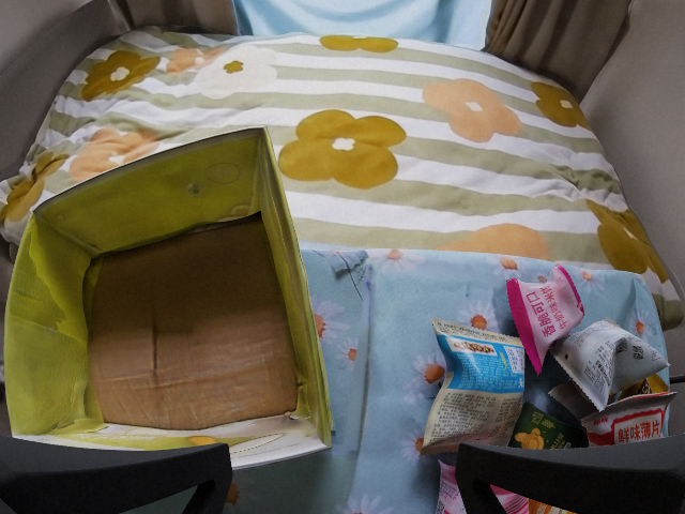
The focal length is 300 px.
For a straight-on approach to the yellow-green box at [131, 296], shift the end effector 10.1 inches to the left and 1.6 inches up.
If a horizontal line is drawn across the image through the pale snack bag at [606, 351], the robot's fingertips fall below it.
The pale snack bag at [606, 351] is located 10.7 inches from the end effector's fingertips.
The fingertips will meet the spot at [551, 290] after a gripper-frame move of 8.8 inches to the right, 1.9 inches up and 7.4 inches forward.
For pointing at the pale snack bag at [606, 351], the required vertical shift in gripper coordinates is down.
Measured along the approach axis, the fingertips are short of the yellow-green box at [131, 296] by 8.7 inches.
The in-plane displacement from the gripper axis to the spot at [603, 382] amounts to 9.2 inches to the right and 1.4 inches down.
